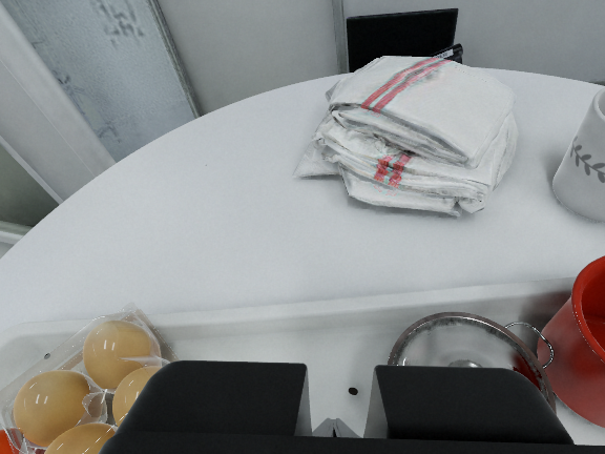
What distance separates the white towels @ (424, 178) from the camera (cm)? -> Depth: 33.0 centimetres.
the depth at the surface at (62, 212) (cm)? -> The camera is 45.3 centimetres from the surface at (62, 212).
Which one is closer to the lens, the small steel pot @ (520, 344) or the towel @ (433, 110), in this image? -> The small steel pot, by the look of it.
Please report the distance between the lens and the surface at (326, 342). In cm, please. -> Looks like 29.2 centimetres.
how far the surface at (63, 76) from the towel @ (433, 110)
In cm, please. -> Somewhere around 88.6 centimetres.
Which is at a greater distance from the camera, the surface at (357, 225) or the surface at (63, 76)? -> The farther one is the surface at (63, 76).
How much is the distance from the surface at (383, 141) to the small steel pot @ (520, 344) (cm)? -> Somewhere around 21.0 centimetres.
